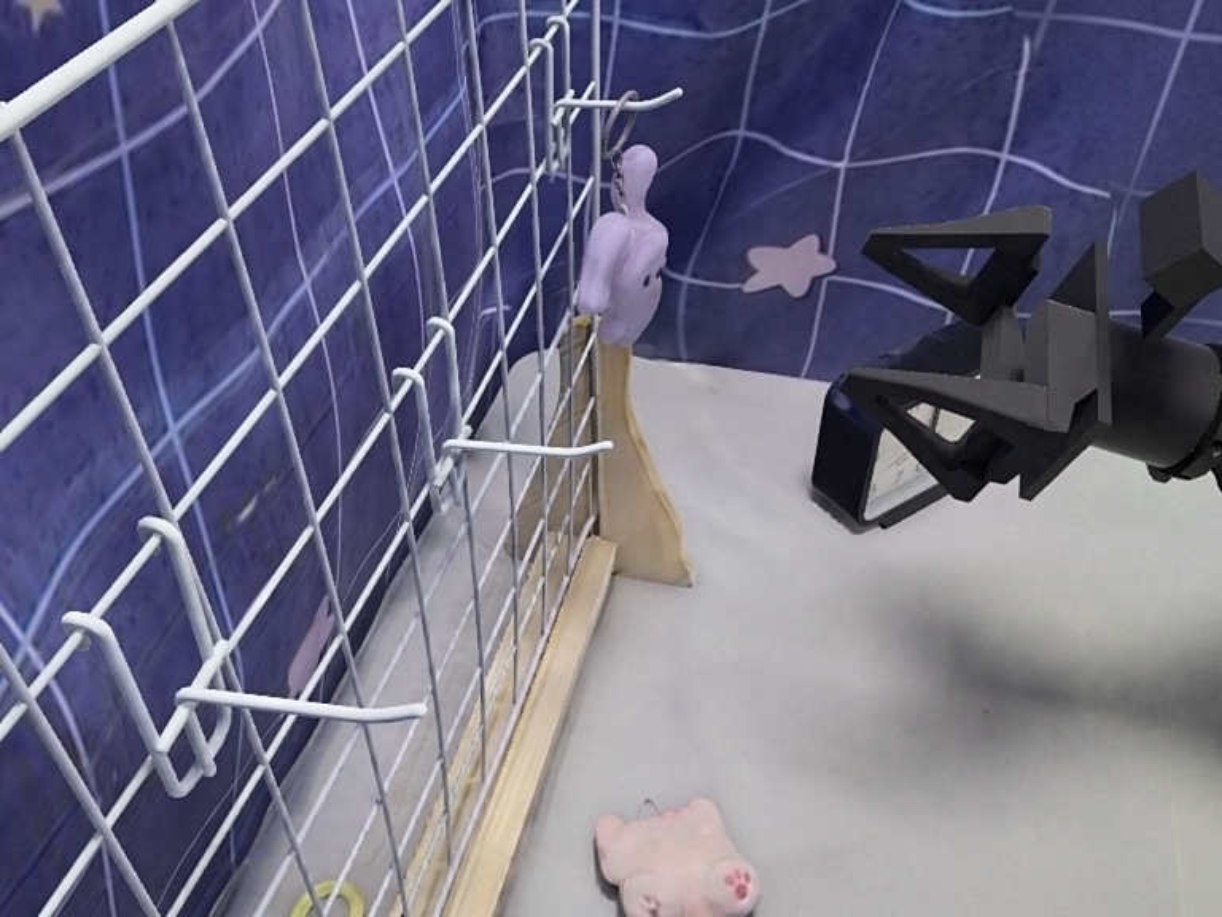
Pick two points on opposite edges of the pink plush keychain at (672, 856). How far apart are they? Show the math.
True size ≈ 7.5 cm
Opposite edges: (598, 856), (743, 856)
Size in the image = 743 − 598 = 145 px
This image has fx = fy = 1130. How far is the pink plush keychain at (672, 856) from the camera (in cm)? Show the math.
Depth = focal length × true size ÷ size in the image = 1130 × 7.5 ÷ 145 = 58.4 cm
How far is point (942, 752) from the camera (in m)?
0.66
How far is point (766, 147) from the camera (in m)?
0.81
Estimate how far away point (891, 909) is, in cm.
59.0
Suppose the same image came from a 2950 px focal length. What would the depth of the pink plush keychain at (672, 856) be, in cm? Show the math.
Depth = focal length × true size ÷ size in the image = 2950 × 7.5 ÷ 145 = 152.6 cm
